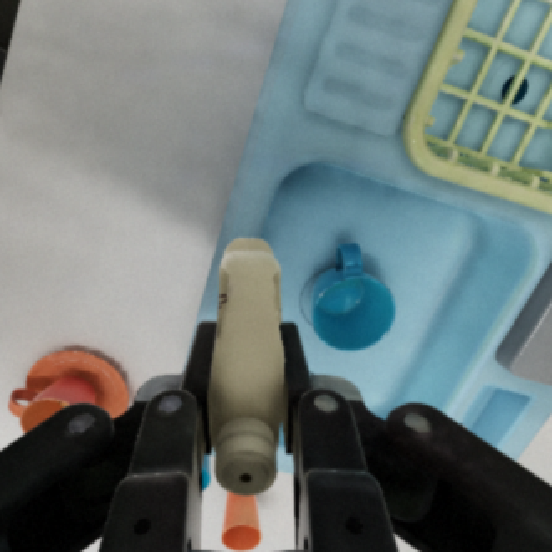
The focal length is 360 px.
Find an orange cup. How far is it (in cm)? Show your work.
Position in the image: (238, 517)
Edge pixels: (224, 520), (260, 525)
Span in pixels = sqrt((260 - 224)**2 + (525 - 520)**2) = 36 px
Real span ~ 3.7 cm
Distance from the camera = focal length * real span / span in pixels = 360 * 3.7 / 36 = 37.0 cm
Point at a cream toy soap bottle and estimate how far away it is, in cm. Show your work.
Position in the image: (260, 357)
Edge pixels: (212, 367), (284, 367)
Span in pixels = 284 - 212 = 72 px
Real span ~ 1.9 cm
Distance from the camera = focal length * real span / span in pixels = 360 * 1.9 / 72 = 9.5 cm
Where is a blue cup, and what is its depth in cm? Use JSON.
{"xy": [343, 313], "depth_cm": 29.4}
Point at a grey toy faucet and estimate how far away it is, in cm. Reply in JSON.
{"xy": [546, 345], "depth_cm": 22.2}
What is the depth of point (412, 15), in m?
0.170
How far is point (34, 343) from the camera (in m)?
0.341
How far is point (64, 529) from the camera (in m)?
0.077
